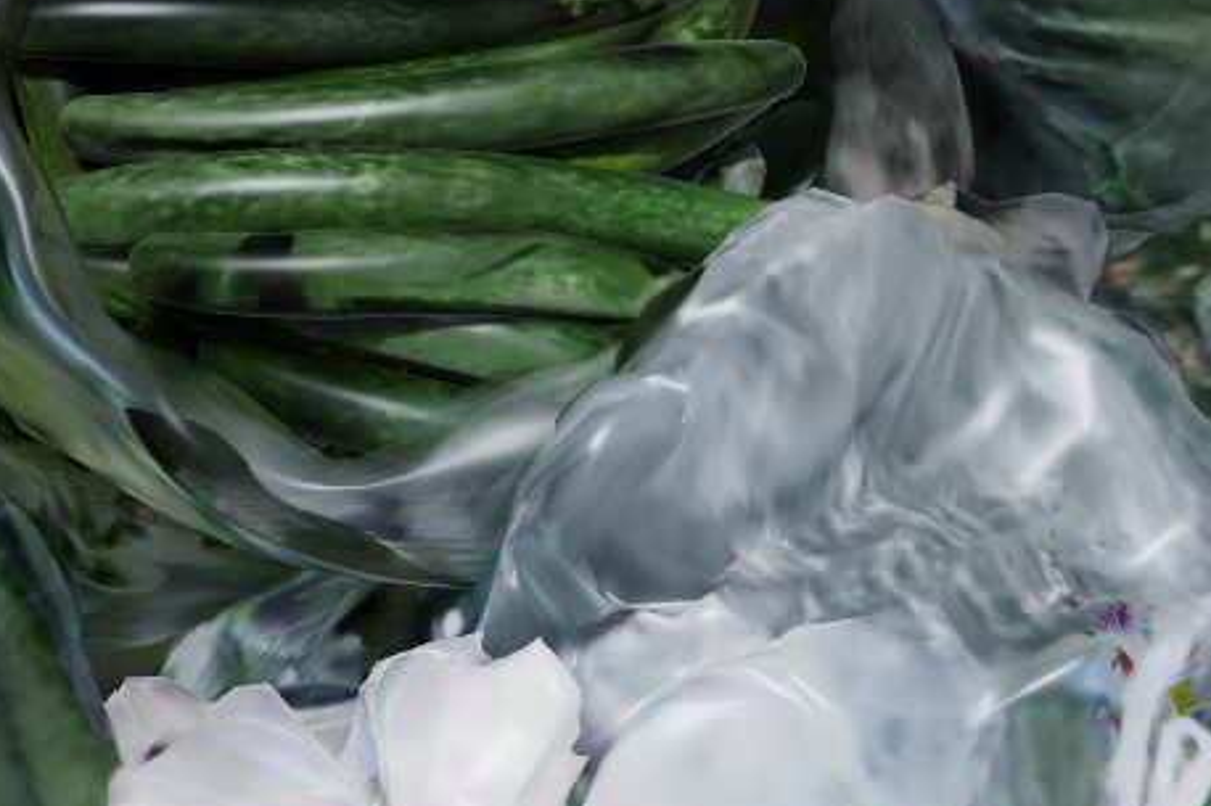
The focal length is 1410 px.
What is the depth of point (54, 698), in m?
0.613
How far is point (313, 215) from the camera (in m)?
0.553
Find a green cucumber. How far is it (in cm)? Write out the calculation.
Pixel: (617, 101)
Opposite edges: (63, 145), (803, 77)
Size in the image = √((803 - 63)² + (145 - 77)²) = 743 px
Real size ≈ 31.8 cm
Distance from the camera = focal length · real size / size in the image = 1410 · 31.8 / 743 = 60.3 cm
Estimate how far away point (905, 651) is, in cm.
53.9
